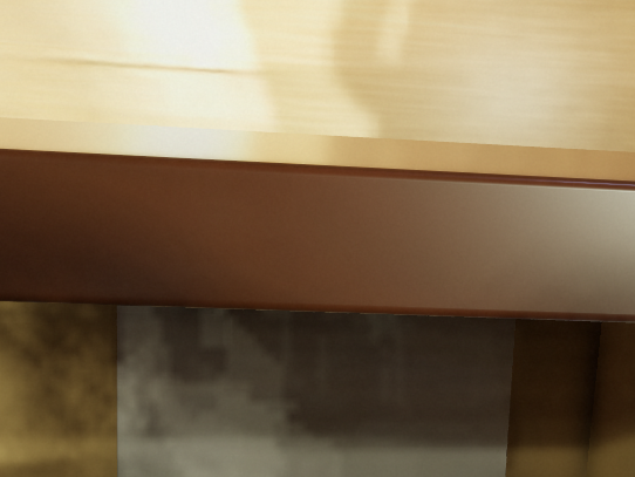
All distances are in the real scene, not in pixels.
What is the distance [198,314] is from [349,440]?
1.69 inches

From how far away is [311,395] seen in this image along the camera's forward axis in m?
0.194

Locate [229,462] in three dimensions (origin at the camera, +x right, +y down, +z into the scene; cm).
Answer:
(-1.9, 4.8, 19.4)

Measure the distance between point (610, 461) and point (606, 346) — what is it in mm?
24

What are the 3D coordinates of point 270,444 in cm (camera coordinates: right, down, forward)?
(-1.0, 4.4, 19.4)

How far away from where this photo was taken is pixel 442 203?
0.093 metres

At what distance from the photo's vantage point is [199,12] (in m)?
0.813

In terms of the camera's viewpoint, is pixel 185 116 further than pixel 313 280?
Yes

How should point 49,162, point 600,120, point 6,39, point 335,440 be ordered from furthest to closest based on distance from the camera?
point 600,120 > point 6,39 > point 335,440 > point 49,162

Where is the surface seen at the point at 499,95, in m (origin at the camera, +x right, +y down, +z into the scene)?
(0.172, -0.135, 0.850)

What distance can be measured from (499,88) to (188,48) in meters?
0.293

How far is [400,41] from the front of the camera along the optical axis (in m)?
0.834

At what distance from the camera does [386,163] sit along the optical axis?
0.101 meters

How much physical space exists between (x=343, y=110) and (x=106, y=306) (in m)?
0.667

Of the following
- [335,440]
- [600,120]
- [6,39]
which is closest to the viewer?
[335,440]

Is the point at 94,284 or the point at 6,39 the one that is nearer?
the point at 94,284

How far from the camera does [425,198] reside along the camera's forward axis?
0.093m

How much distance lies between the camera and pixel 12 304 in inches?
7.33

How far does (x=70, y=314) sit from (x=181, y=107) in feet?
2.146

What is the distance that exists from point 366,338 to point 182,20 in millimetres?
670

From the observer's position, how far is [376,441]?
197mm

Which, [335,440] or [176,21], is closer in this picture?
[335,440]

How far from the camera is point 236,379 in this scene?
0.191 m
